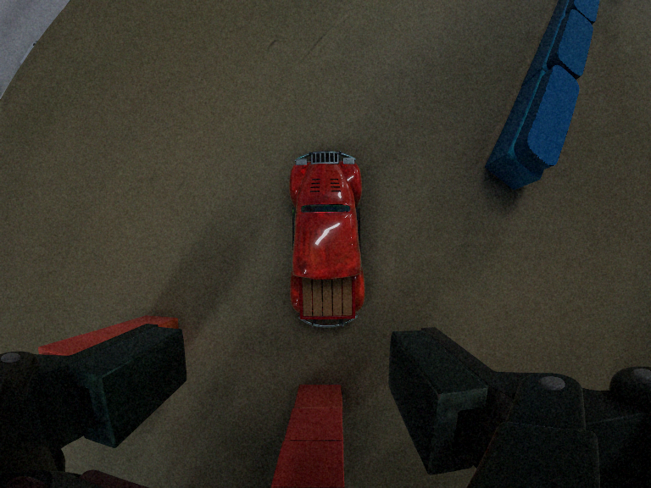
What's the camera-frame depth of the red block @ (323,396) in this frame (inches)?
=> 7.9 in
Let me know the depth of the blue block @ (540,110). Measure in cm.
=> 17.2 cm
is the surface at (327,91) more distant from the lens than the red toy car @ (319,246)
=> yes
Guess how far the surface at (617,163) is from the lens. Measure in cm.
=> 22.6 cm
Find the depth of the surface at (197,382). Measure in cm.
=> 22.4 cm
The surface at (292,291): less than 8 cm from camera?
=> no
